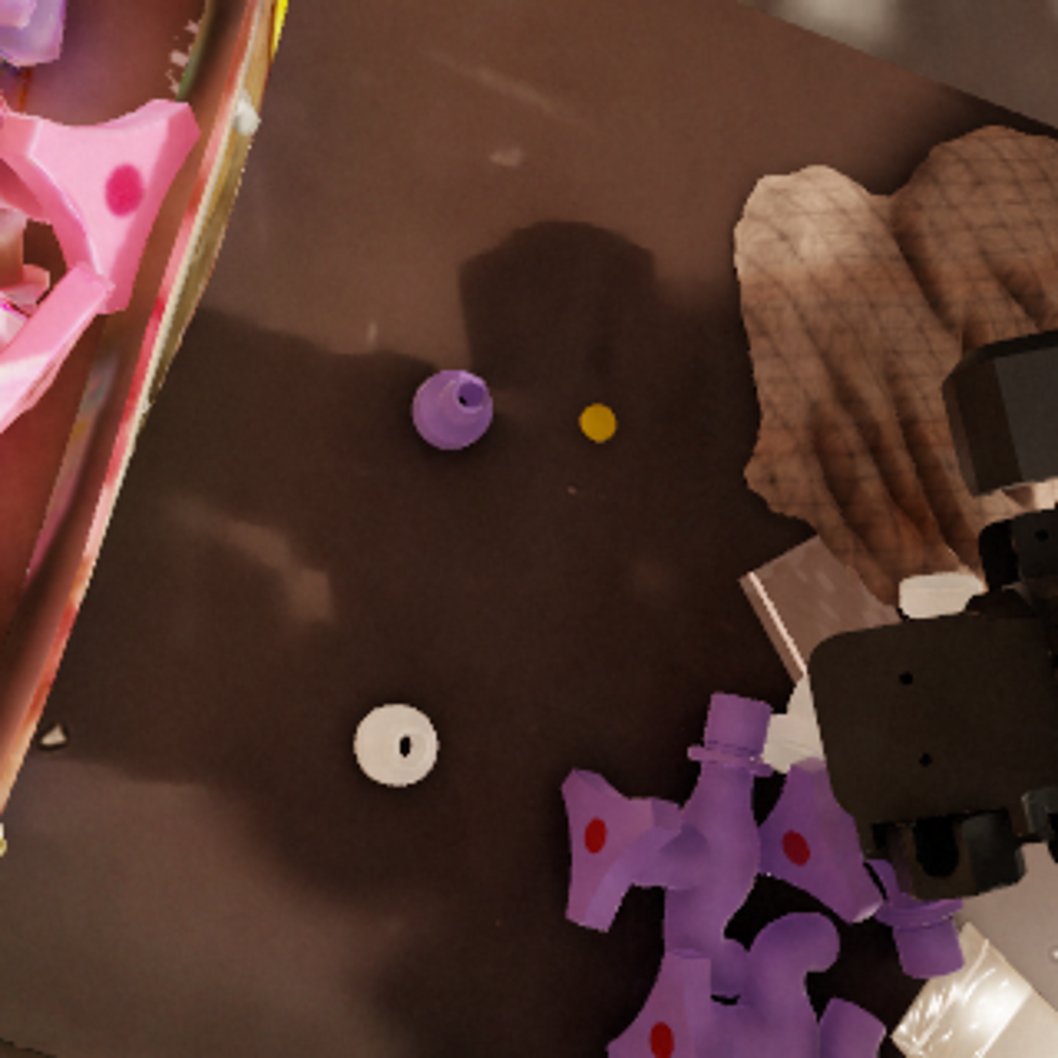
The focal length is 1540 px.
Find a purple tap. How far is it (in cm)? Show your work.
Position in the image: (633, 851)
Edges: (568, 827), (760, 849)
Apparent span = sqrt((760 - 568)^2 + (849 - 827)^2) = 193 px
True span: about 5.9 cm
Depth = focal length * true span / apparent span = 1540 * 5.9 / 193 = 47.1 cm
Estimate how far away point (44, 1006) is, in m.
0.460
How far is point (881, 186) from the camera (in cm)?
53.3
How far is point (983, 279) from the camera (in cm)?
52.2
